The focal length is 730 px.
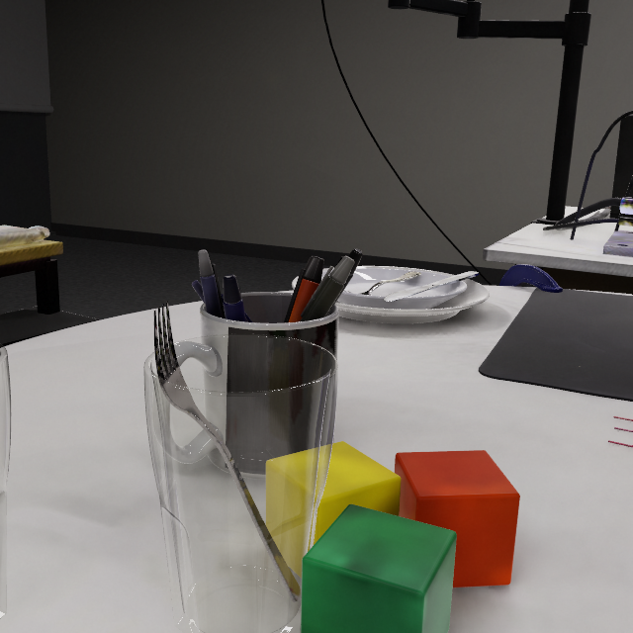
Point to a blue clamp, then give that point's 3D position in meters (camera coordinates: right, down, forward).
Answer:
(522, 275), at (0.295, -0.059, 1.039)

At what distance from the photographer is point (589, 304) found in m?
0.938

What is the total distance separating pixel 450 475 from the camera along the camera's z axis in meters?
0.356

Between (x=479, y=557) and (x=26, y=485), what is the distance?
0.885 ft

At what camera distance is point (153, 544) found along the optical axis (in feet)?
1.249

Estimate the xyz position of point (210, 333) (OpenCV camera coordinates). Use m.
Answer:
(-0.064, 0.010, 0.440)

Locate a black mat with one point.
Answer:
[585, 327]

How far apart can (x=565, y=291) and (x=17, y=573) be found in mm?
836

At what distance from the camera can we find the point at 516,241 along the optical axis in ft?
4.241

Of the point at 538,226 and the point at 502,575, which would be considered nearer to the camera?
the point at 502,575

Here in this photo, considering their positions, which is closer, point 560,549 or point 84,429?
point 560,549

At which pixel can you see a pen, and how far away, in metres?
(234, 313), 0.428 metres

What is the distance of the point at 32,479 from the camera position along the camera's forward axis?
44.7 cm

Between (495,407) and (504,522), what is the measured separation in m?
0.247

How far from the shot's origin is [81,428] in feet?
1.712

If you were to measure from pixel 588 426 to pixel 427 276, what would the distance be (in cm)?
43.1

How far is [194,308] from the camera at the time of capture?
0.873 m

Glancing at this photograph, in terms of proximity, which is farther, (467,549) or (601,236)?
(601,236)

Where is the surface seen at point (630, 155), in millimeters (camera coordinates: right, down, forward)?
(701, -359, 1622)

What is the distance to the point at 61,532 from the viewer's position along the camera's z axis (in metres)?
0.389
